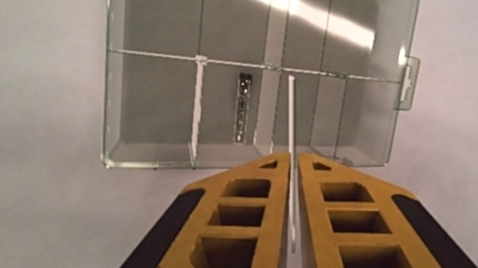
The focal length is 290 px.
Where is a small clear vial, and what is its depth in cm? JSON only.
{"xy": [239, 122], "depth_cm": 20.9}
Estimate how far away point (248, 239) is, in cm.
5.4
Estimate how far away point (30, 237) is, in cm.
19.0
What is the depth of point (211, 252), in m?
0.057
